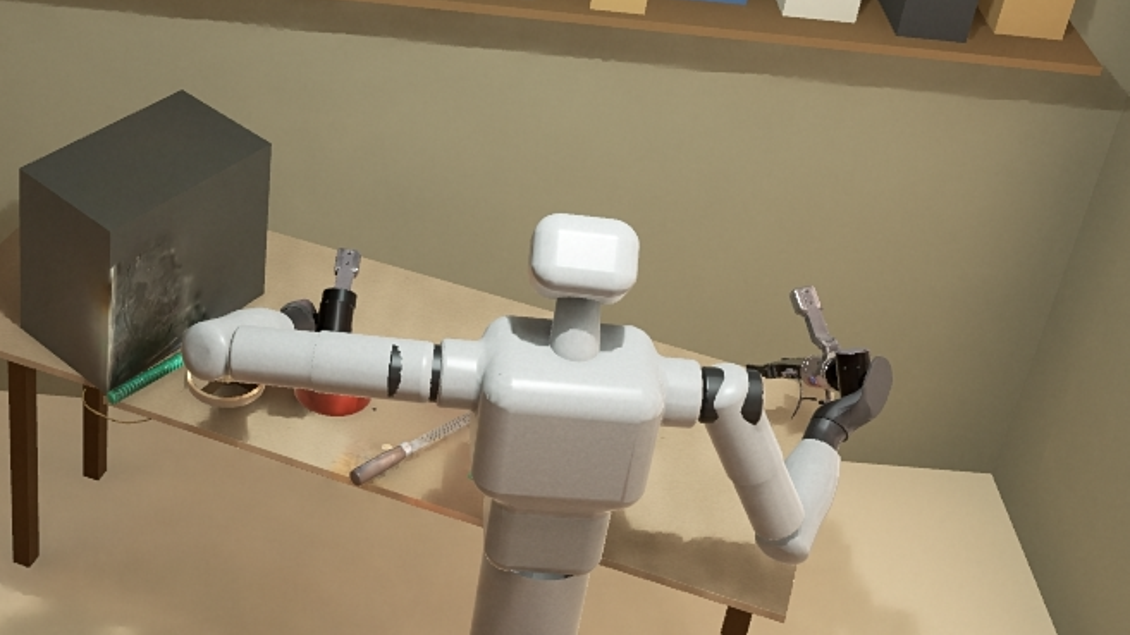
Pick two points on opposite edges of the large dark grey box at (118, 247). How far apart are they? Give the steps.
Physical span: about 52.5 cm
Edges: (20, 306), (271, 156)
Span in pixels = sqrt((271 - 20)^2 + (306 - 156)^2) = 292 px
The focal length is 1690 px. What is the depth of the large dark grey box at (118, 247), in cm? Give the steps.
Depth = focal length * physical span / span in pixels = 1690 * 52.5 / 292 = 303.9 cm
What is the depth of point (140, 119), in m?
3.120
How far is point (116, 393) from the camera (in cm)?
293.3
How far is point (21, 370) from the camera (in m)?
3.342
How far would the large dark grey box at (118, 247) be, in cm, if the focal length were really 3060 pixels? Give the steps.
Depth = focal length * physical span / span in pixels = 3060 * 52.5 / 292 = 550.2 cm
